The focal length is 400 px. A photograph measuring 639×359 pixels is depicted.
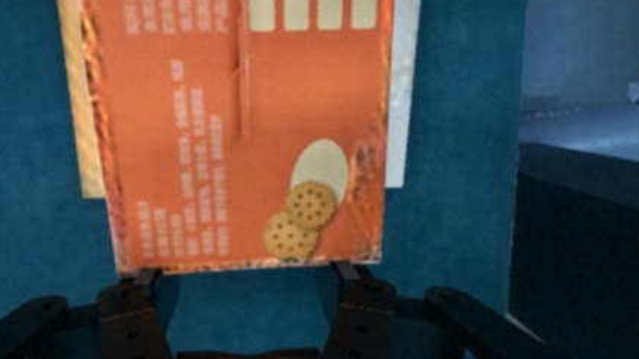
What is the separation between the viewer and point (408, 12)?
0.587ft

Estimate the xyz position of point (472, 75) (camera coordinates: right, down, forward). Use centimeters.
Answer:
(6.5, -4.5, 19.5)

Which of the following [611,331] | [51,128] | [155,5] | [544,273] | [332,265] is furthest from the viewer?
[544,273]

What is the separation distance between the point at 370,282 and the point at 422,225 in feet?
0.331

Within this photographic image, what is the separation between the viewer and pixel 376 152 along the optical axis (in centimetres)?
12.6

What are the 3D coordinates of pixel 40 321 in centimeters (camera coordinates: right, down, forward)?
(-6.6, 3.4, 8.5)

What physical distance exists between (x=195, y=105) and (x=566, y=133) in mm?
618

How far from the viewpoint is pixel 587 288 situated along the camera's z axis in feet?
1.113

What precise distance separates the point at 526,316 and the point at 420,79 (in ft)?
1.028

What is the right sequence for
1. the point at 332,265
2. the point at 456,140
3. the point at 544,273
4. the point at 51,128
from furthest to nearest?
the point at 544,273
the point at 456,140
the point at 51,128
the point at 332,265

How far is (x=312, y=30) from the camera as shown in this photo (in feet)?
0.381

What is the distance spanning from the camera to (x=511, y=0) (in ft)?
0.628

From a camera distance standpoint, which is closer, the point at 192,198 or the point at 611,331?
the point at 192,198

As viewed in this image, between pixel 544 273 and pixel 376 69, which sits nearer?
pixel 376 69

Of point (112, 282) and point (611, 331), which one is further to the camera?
point (611, 331)

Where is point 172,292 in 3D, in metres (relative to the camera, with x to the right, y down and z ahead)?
(-0.052, 0.040, 0.133)

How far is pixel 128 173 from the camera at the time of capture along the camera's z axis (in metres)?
0.113

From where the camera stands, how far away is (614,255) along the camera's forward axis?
0.318 m

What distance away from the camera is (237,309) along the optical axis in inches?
7.83

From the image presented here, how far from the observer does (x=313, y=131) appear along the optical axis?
0.122m

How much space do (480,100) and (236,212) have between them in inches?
5.16

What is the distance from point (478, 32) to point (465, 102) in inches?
1.14

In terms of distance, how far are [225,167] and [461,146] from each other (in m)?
0.125
